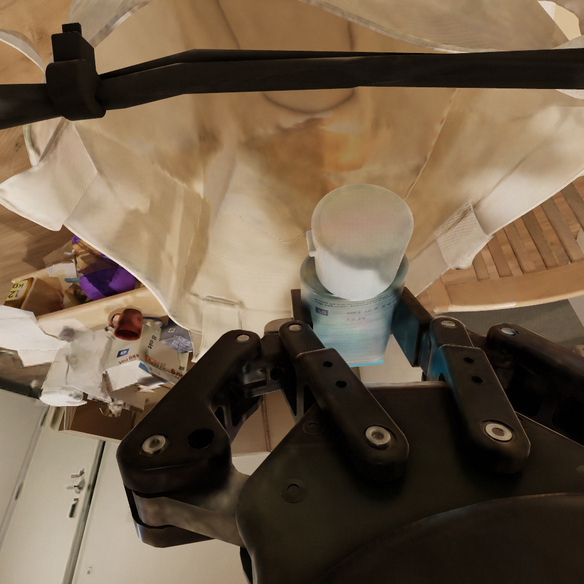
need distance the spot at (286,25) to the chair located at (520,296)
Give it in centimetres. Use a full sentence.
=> The direct distance between the spot at (286,25) and the chair located at (520,296) works out to 67.7cm.
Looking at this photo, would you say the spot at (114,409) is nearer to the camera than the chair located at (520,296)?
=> No
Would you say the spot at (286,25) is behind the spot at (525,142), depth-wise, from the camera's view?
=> Yes
